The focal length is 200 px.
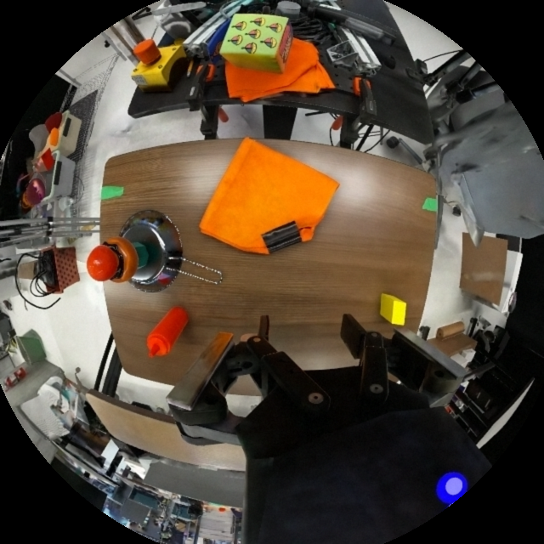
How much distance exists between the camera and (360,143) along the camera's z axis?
0.634 m

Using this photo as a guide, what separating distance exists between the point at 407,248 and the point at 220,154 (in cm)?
34.1

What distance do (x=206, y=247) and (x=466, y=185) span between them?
785 millimetres

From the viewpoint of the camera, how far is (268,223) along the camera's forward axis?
262 millimetres

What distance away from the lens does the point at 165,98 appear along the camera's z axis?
22.7 centimetres

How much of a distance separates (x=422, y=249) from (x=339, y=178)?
20.0 cm

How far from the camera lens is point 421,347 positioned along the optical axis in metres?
0.088

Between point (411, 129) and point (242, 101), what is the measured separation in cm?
30.7

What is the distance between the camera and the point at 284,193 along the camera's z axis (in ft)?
0.839

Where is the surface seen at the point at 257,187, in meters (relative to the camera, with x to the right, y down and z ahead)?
(-0.019, -0.113, 0.254)

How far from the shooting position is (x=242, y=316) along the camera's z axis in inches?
12.16

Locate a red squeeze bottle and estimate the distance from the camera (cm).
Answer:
(165, 331), 23.0 cm

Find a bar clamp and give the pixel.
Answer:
(196, 102)

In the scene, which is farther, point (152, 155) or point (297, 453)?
point (152, 155)

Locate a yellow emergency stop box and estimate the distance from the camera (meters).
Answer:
(167, 70), 0.180 meters

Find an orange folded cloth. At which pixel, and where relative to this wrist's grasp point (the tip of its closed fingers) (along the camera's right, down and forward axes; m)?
(284, 191), offset (-0.012, -0.149, 0.089)

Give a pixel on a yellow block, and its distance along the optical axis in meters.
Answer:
(392, 310), 0.274 meters

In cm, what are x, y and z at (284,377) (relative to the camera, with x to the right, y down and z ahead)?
(0.5, 4.4, 7.6)

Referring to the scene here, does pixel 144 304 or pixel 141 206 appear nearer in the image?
pixel 141 206

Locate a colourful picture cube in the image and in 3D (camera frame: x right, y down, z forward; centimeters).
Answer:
(258, 45), at (-1.6, -28.1, 13.6)

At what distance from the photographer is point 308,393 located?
6.6 centimetres

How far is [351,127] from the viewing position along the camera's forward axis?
0.278m

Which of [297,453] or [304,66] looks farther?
[304,66]
